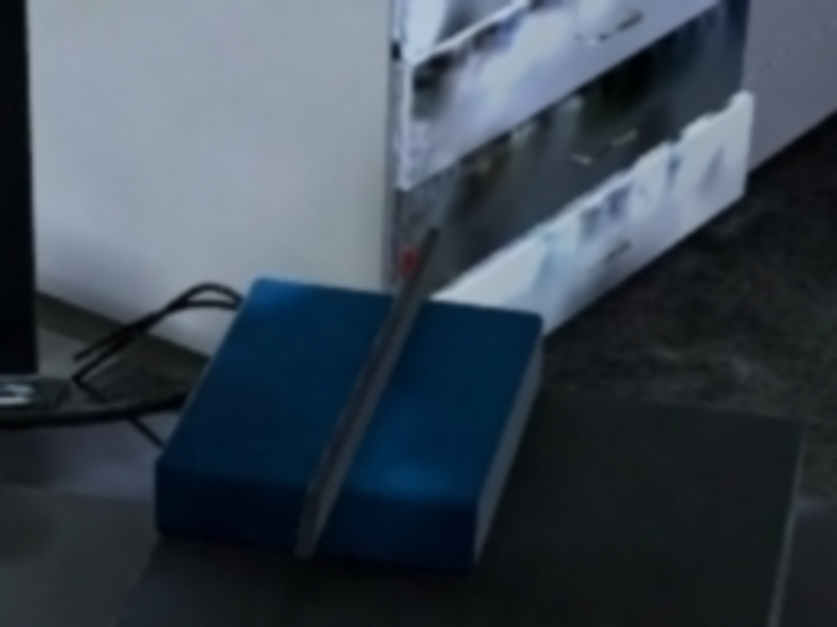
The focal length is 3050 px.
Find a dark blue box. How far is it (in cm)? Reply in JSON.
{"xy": [357, 428], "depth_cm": 163.5}
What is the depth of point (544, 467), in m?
1.746
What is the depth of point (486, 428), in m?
1.676
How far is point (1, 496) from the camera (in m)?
1.878
